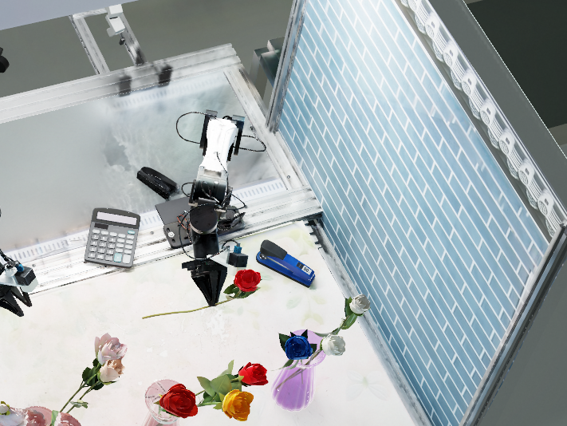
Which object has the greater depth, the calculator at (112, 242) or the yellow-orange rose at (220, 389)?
The calculator.
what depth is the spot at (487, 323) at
Approx. 366 centimetres.
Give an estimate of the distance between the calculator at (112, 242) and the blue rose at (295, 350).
Approx. 79 centimetres.
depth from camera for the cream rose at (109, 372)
Approx. 345 centimetres.
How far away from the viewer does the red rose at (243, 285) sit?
Approx. 349 centimetres.
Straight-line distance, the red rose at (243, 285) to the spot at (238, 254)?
Approx. 13 centimetres.
